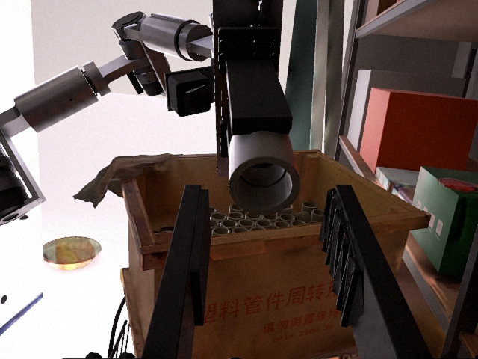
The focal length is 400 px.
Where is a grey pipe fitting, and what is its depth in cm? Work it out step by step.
Position in the image: (262, 188)
Opposite edges: (264, 131), (264, 215)
Size in pixels = 215 − 131 = 84 px
True size ≈ 4.0 cm
Distance = focal length × true size / size in pixels = 400 × 4.0 / 84 = 19.0 cm
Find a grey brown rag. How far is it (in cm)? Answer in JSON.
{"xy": [127, 166], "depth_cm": 65.8}
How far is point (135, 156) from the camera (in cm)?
70.7
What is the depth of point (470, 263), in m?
0.472
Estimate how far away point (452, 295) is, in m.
0.565
